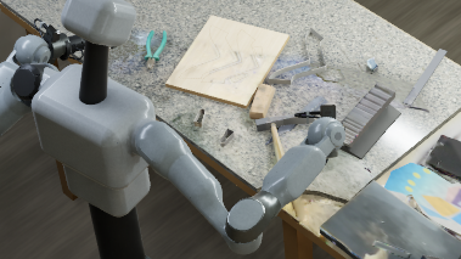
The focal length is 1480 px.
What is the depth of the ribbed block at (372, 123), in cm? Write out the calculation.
Physical size ≈ 11.7 cm
Endpoints: (354, 108), (383, 133)
Apparent size = sqrt((383 - 354)^2 + (133 - 108)^2) = 38 px
Distance from the camera = focal length * physical size / apparent size = 1480 * 11.7 / 38 = 455.7 cm
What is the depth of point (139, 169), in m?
3.940
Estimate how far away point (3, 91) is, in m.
4.057
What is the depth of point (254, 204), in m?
3.662
